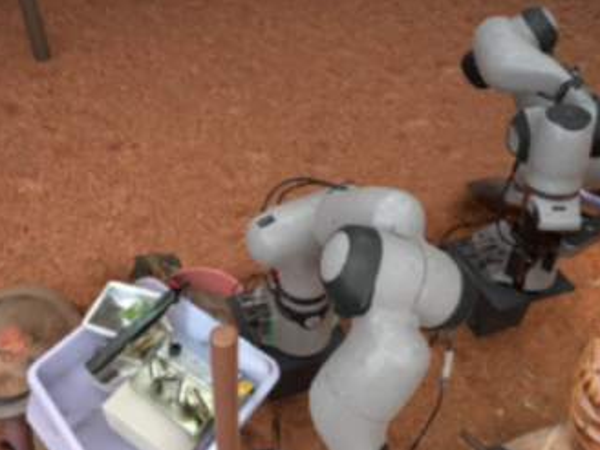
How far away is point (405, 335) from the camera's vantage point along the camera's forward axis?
2.294ft

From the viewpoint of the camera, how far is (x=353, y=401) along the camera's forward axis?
0.708 m

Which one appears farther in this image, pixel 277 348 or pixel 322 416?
pixel 277 348

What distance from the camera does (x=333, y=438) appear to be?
0.741 m

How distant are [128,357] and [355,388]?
411 mm

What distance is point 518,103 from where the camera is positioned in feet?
4.476

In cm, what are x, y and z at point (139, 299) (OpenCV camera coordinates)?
(-28.8, 13.4, 99.7)

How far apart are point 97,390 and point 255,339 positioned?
1.410 feet

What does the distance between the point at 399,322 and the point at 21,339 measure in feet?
3.184

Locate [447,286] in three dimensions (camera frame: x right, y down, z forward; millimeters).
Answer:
(186, 79, 739)

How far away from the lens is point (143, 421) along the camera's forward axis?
0.824m

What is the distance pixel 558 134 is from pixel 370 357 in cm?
51.7

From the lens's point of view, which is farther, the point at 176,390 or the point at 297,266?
the point at 297,266

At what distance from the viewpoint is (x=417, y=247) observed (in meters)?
0.746

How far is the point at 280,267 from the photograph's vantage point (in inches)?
40.82

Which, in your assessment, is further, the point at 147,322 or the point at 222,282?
the point at 222,282

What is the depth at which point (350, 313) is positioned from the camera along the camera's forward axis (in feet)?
2.330
